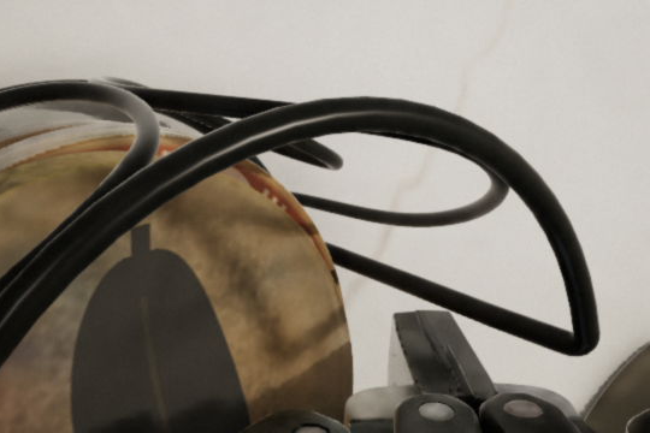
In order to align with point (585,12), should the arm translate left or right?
right

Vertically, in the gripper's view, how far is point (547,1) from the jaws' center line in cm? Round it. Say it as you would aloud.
six centimetres up

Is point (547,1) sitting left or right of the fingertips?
right

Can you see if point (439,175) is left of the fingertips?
no

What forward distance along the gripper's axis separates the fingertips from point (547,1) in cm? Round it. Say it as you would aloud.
nine centimetres

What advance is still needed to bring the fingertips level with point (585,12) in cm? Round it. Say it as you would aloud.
ten centimetres

